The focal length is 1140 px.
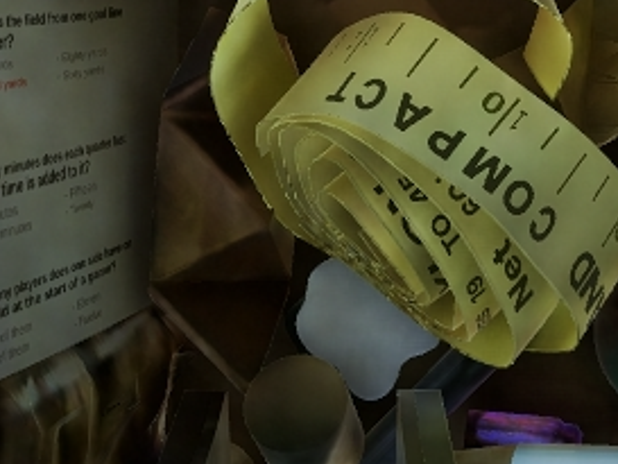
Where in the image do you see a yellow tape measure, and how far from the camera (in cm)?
[508, 200], 15.2 cm

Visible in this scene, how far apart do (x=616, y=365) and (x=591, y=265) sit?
31mm

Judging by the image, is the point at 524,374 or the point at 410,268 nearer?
the point at 410,268

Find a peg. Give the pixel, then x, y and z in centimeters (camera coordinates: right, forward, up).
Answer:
(302, 447), at (-0.1, 19.2, -3.6)

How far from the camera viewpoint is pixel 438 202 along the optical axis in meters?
0.15

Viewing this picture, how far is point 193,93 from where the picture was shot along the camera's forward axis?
0.19 m

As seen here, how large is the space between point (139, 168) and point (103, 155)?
11mm

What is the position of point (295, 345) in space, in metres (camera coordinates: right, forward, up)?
(-0.003, 0.216, -0.021)

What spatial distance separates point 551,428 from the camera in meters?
0.20

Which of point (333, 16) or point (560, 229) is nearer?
point (560, 229)

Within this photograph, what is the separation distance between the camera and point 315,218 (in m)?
0.20

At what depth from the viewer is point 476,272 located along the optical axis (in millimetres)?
165

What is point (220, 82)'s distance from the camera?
0.17 meters

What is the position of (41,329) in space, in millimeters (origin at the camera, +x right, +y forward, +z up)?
(-43, 185, -16)

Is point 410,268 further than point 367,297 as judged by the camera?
No

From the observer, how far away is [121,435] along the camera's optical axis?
213 millimetres

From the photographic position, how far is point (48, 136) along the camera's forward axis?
18.2 centimetres

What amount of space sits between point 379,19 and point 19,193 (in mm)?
61

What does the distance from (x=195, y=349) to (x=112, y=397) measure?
0.03 meters
